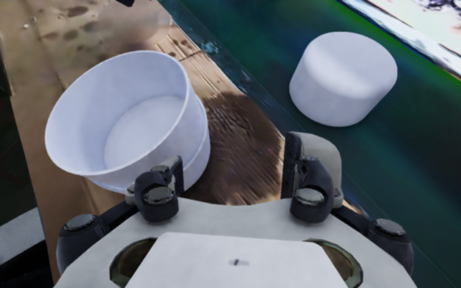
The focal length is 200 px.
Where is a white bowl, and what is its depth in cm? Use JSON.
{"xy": [147, 107], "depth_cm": 31.1}
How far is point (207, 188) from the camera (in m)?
0.305
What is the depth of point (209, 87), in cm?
39.0
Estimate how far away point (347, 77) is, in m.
0.308
